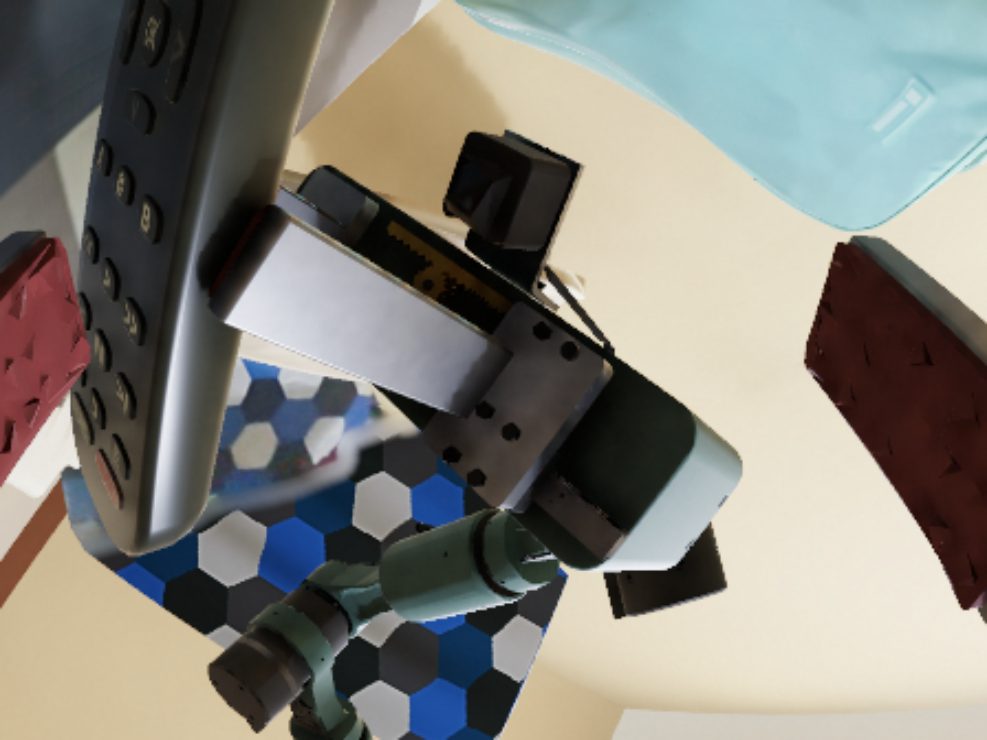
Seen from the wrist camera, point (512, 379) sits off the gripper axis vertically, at 4.7 centimetres down.
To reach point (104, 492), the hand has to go left.
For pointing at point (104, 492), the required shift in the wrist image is down.
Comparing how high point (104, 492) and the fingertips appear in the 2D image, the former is lower.
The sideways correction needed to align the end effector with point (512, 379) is 1.4 centimetres to the right.
